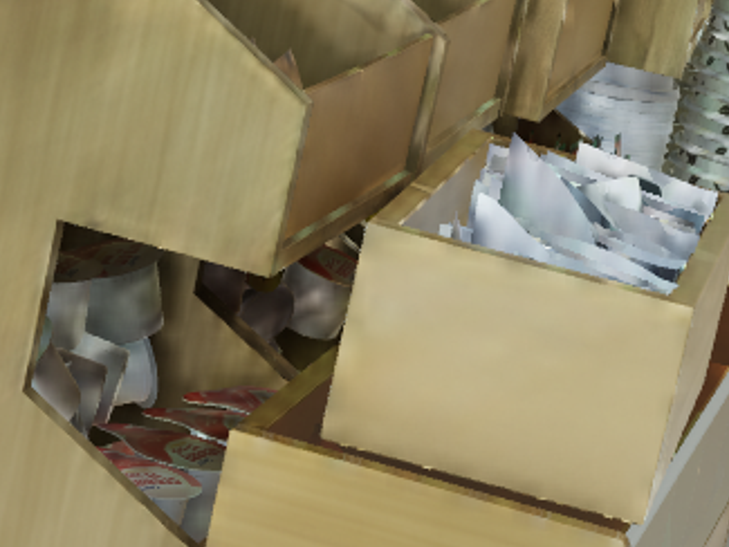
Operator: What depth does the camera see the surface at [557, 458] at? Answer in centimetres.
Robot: 94.3
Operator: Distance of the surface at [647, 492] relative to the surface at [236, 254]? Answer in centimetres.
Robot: 12.9
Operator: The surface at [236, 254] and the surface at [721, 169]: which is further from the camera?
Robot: surface at [721, 169]
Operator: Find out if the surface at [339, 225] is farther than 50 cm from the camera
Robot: Yes.
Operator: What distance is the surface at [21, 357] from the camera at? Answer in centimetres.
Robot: 99.3
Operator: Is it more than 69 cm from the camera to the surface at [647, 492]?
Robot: Yes.
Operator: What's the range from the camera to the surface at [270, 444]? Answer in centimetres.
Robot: 94.4
